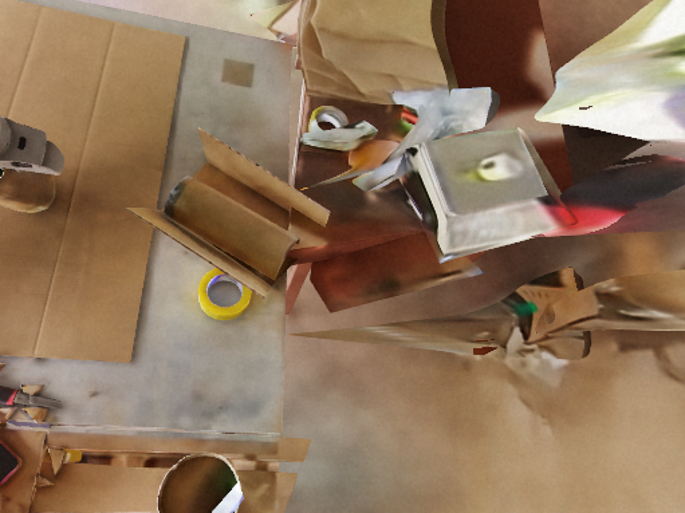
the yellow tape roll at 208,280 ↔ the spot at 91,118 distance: 1.9 feet
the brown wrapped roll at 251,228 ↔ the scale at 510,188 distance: 2.3 feet
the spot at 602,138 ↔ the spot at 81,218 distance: 5.7 feet
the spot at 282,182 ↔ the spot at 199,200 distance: 0.7 feet
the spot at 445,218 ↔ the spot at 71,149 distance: 3.2 feet
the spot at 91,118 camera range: 4.7 feet
